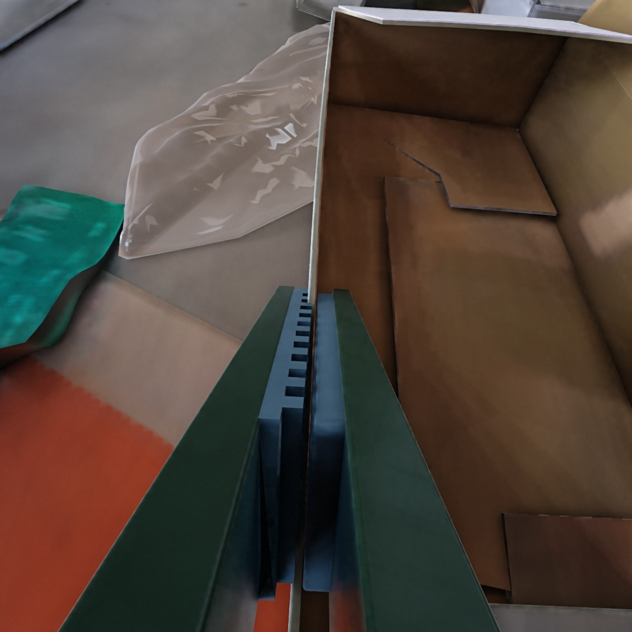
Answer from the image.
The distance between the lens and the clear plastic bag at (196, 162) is 0.154m.
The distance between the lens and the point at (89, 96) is 0.209m.
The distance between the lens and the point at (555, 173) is 0.141m.
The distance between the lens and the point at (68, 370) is 0.124m.
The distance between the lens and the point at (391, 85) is 0.155m.
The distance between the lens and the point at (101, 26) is 0.253m.
